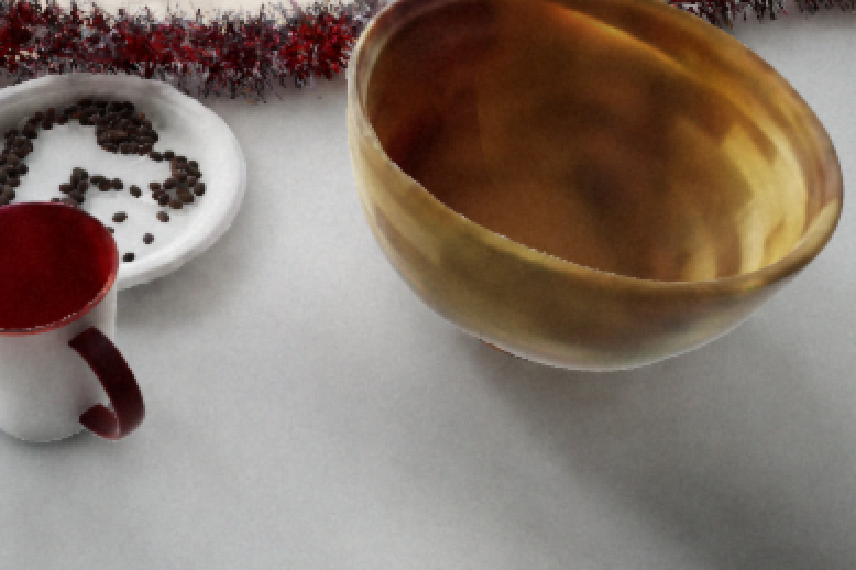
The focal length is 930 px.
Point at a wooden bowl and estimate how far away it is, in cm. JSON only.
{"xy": [557, 243], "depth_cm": 66.2}
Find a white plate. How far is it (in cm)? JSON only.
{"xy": [201, 183], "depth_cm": 66.8}
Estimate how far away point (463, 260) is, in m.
0.48
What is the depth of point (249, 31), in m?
0.76
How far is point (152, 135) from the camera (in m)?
0.70
